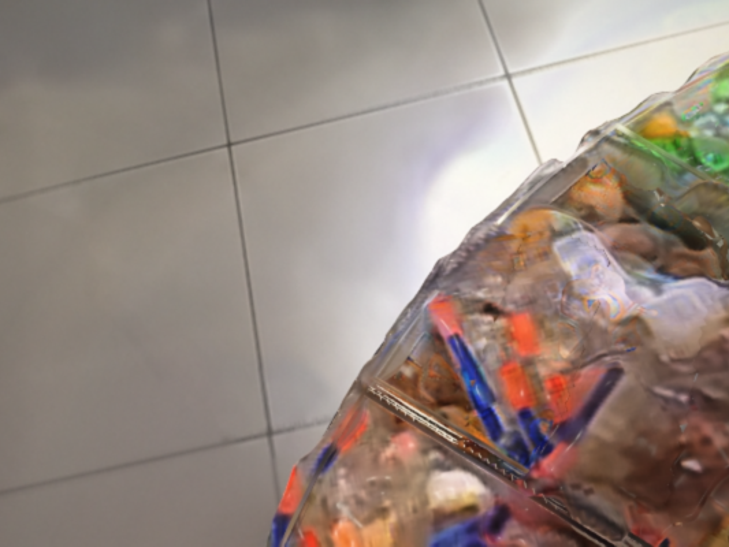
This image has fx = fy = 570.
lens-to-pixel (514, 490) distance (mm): 296
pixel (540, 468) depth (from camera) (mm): 292
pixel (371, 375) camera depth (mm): 371
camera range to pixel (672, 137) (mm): 409
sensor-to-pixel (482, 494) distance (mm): 323
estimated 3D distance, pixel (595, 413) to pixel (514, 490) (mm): 58
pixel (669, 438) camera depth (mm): 287
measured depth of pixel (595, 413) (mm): 282
